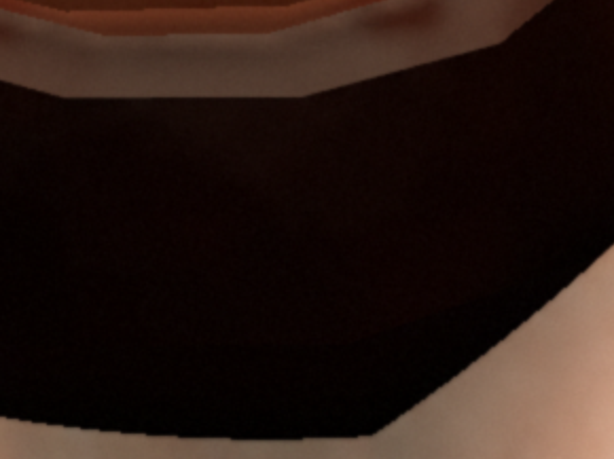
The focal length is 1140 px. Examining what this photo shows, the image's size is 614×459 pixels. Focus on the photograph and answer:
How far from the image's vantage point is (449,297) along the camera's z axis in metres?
0.02

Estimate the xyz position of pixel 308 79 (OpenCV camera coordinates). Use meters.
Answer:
(0.000, -0.002, 0.019)

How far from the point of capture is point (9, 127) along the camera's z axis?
0.02 m

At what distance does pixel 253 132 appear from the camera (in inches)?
0.72

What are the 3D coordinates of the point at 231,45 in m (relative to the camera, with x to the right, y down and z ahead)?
(-0.001, -0.003, 0.020)

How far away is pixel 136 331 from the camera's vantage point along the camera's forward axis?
1.8cm

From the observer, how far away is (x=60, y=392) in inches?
0.73

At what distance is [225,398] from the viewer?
0.74 inches

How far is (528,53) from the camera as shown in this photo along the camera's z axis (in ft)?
0.07

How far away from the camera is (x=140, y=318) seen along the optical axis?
18 millimetres

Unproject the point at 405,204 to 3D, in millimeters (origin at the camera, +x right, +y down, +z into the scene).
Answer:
(2, 0, 19)

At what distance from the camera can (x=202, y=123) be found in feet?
0.06
